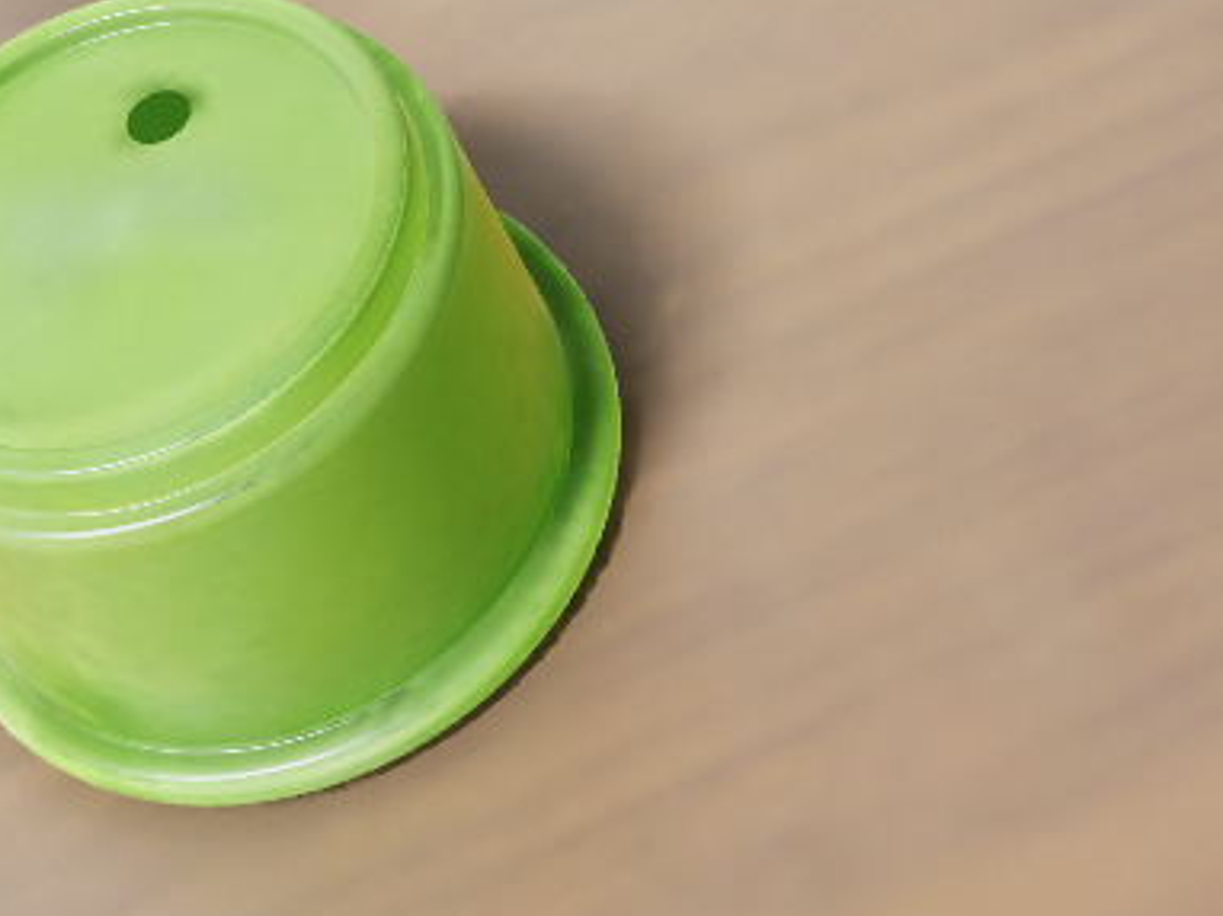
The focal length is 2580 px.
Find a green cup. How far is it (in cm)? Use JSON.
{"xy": [129, 379], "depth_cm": 15.1}
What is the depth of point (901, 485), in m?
0.17
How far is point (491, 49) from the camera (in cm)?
20.2
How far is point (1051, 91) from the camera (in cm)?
18.6
